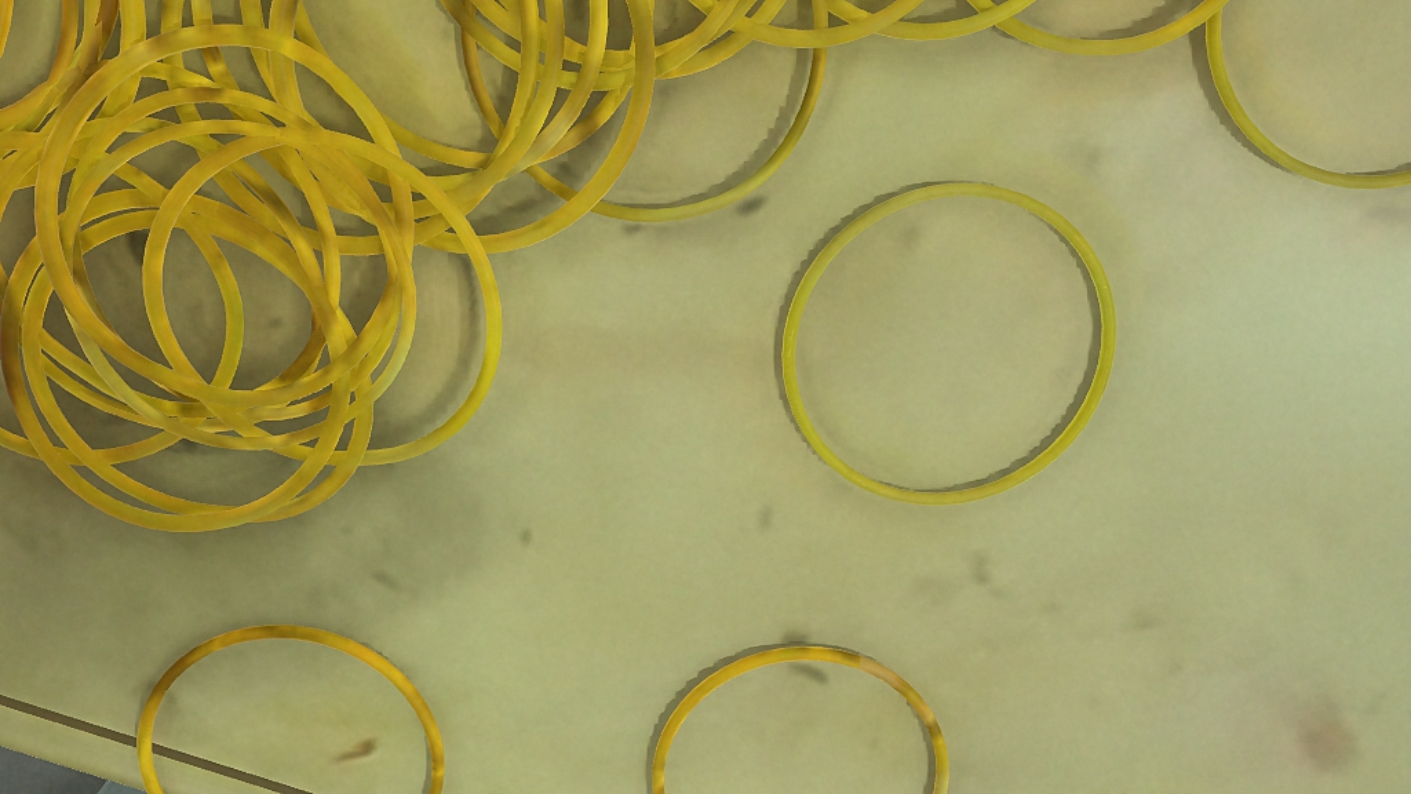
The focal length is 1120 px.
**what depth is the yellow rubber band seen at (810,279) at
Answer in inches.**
6.0in

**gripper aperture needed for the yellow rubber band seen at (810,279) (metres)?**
0.047m

